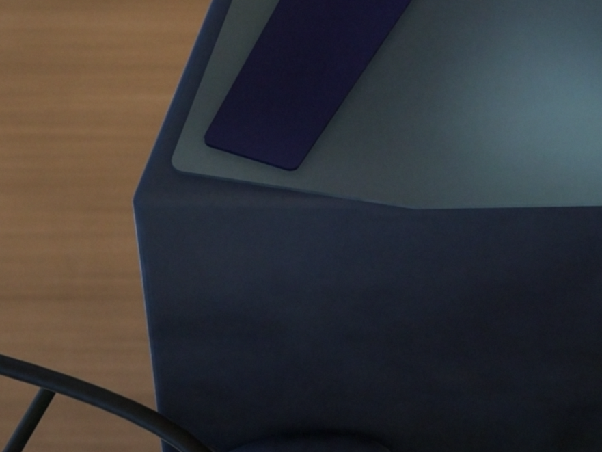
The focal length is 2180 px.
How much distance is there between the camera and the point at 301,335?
0.506 metres

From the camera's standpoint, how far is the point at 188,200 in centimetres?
45.5

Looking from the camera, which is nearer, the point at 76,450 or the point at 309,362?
the point at 309,362

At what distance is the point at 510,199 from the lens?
44.9 centimetres

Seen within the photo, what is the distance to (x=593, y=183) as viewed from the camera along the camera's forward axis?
0.450 meters

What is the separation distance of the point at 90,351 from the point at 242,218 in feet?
0.808

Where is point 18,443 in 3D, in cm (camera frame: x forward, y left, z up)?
(56.5, 7.3, -5.6)

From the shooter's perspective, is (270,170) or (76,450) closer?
(270,170)

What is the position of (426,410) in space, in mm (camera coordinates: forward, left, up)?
(540, -31, -46)

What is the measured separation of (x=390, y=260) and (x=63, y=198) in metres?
0.275

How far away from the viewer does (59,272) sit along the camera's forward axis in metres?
0.712

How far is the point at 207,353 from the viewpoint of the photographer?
516 mm

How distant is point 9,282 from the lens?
27.98 inches

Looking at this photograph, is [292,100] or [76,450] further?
[76,450]

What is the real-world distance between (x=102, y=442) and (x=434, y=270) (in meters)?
0.228

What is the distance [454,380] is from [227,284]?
0.231ft

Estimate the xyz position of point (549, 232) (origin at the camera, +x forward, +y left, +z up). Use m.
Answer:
(0.458, -0.052, -0.001)

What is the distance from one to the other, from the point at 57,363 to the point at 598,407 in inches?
8.60

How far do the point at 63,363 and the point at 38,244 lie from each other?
1.83 inches

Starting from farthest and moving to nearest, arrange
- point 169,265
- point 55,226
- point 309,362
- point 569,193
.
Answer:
1. point 55,226
2. point 309,362
3. point 169,265
4. point 569,193

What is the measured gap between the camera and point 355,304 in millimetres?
491

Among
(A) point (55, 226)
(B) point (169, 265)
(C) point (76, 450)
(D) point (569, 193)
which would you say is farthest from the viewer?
(A) point (55, 226)

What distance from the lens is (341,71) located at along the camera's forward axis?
468mm
